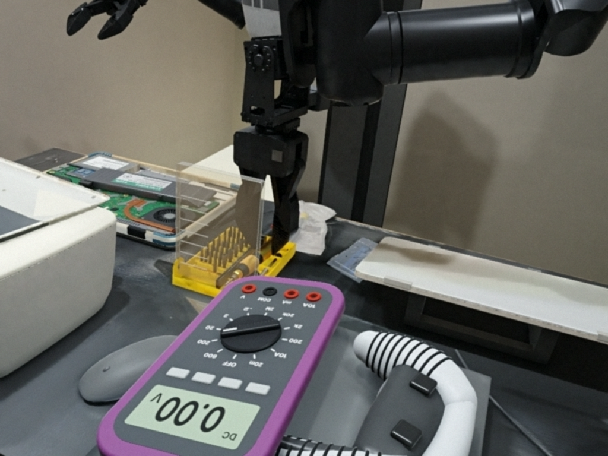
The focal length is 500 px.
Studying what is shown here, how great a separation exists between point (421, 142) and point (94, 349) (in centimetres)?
145.7

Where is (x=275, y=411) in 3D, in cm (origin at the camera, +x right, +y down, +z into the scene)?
(-2.1, 13.4, 36.7)

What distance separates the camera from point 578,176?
1.615 metres

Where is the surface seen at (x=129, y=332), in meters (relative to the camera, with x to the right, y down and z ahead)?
(-0.194, 0.116, 0.557)

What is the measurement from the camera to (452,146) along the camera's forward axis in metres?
1.733

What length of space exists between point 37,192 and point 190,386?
0.338 meters

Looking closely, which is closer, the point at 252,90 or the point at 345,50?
the point at 345,50

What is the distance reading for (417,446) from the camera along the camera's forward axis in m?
0.356

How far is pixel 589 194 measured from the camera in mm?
1623

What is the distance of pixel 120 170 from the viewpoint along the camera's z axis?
0.918m

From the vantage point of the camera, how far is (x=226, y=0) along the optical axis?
1.194 metres

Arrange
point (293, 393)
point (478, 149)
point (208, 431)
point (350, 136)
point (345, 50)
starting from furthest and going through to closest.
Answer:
point (478, 149)
point (350, 136)
point (345, 50)
point (293, 393)
point (208, 431)

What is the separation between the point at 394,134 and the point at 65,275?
78.5 cm

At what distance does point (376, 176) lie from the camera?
1.120m

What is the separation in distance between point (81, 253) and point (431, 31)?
0.422 metres

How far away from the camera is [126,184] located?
82.7 centimetres

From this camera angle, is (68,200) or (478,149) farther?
(478,149)
